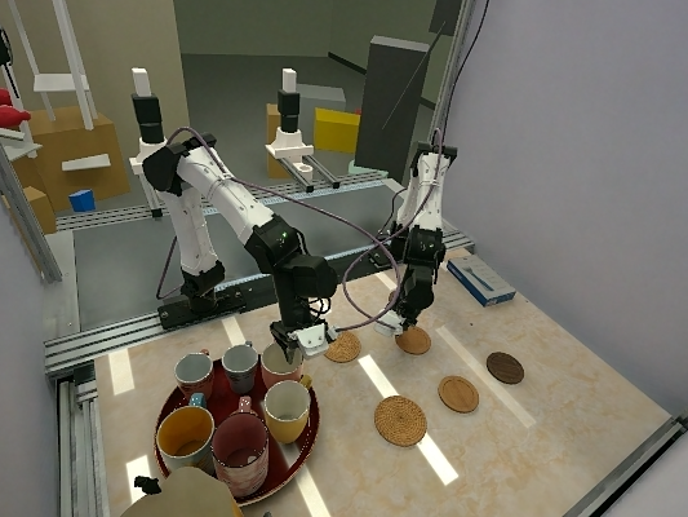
<question>the depth at the light brown wooden coaster @ <449, 390>?
(A) 26.3 cm
(B) 154.1 cm
(C) 85.4 cm
(D) 47.4 cm</question>
<answer>(C) 85.4 cm</answer>
<question>Camera distance of the blue-grey cup @ <242, 367>?
(A) 369.8 cm
(B) 82.2 cm
(C) 174.3 cm
(D) 38.7 cm</question>
<answer>(B) 82.2 cm</answer>
<question>i need the depth for the spot at pixel <372, 199>
(A) 57.3 cm
(B) 250.6 cm
(C) 153.2 cm
(D) 93.7 cm</question>
<answer>(C) 153.2 cm</answer>
<question>Compute the depth of the woven tan coaster @ <402, 428> in camera coordinates.
(A) 169.2 cm
(B) 77.3 cm
(C) 35.3 cm</question>
<answer>(B) 77.3 cm</answer>
<question>Who's closer to the camera, the spot at pixel <125, 275> or the pink cup @ <232, 463>?
(A) the pink cup @ <232, 463>
(B) the spot at pixel <125, 275></question>
<answer>(A) the pink cup @ <232, 463></answer>
<question>The yellow cup @ <293, 405> vs the spot at pixel <171, 313>: is the first one farther from the camera?
(A) No
(B) Yes</question>
<answer>(A) No</answer>
<question>How far does the woven tan coaster @ <402, 428> sit from the yellow cup @ <293, 405>?
(A) 22.5 cm
(B) 15.0 cm</question>
<answer>(A) 22.5 cm</answer>
<question>Of the two, the spot at pixel <297, 291> and the spot at pixel <603, 304>, which one is farther back?
(A) the spot at pixel <603, 304>
(B) the spot at pixel <297, 291></question>
<answer>(A) the spot at pixel <603, 304></answer>
